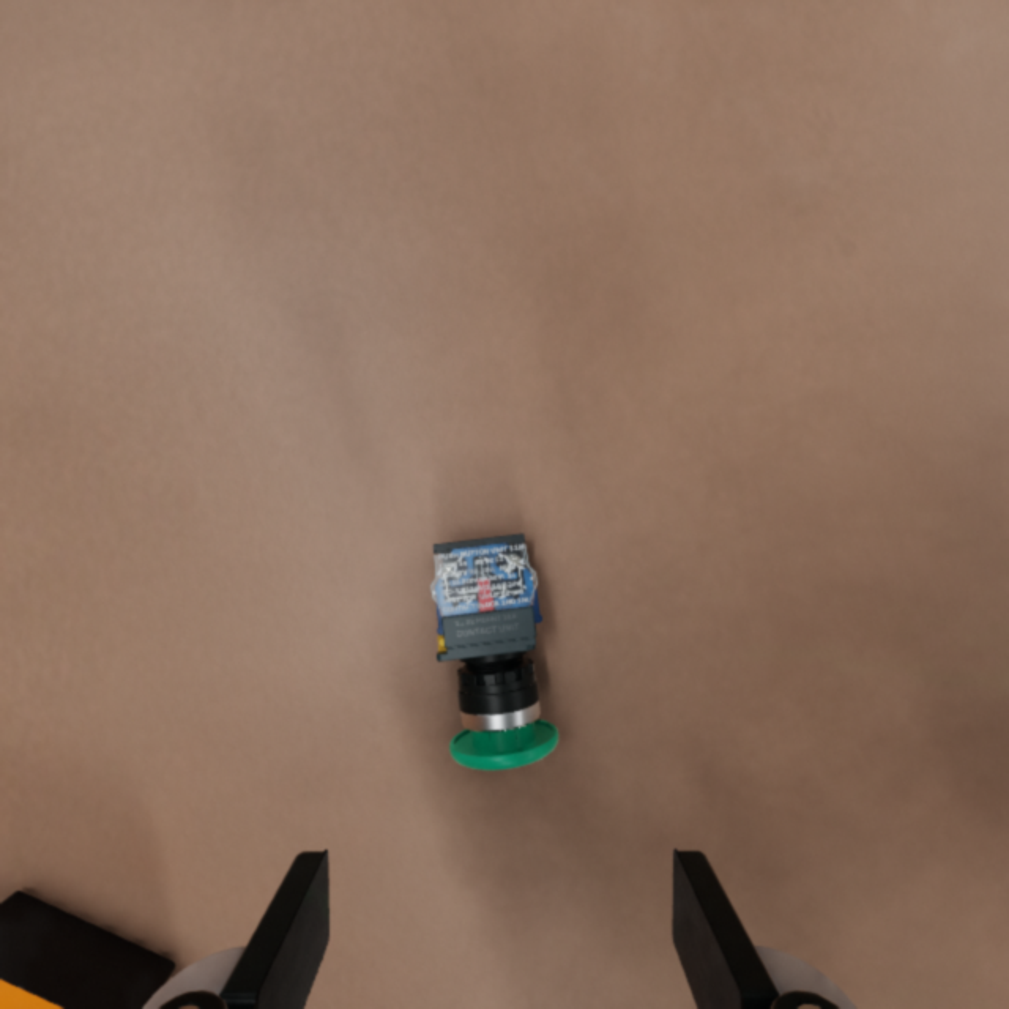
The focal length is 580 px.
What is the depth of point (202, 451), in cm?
23.2
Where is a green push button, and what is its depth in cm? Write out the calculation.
Location: (497, 590)
Opposite edges: (476, 539), (507, 769)
Apparent size = √((507 − 476)² + (769 − 539)²) = 232 px
Physical size ≈ 7.7 cm
Depth = focal length × physical size / apparent size = 580 × 7.7 / 232 = 19.2 cm
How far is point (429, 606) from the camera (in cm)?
23.3
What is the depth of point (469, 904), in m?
0.234
